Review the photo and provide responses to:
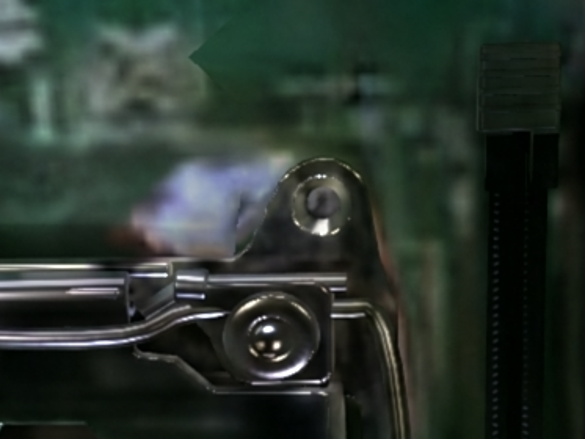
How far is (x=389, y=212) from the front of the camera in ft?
0.468

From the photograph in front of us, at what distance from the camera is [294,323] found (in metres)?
0.139

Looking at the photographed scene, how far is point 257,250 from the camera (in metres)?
0.143

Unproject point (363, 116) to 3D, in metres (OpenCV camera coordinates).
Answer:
(0.007, -0.010, 0.141)

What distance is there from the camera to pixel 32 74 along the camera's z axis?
14.3 cm

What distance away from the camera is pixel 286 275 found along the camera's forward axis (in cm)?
14.1

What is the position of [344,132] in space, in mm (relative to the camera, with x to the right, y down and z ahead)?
(5, -9, 141)

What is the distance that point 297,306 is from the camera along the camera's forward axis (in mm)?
138

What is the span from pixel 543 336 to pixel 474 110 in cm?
2.3

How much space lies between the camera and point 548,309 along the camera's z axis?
143 mm

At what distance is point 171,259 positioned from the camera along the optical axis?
0.145m

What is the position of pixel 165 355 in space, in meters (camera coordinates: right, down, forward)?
(-0.013, 0.014, 0.147)

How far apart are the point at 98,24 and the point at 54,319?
0.029 meters

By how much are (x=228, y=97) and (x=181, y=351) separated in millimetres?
26

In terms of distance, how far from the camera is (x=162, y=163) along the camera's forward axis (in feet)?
0.473

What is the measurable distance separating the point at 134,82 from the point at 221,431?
0.036 metres

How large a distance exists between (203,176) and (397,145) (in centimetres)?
2.0
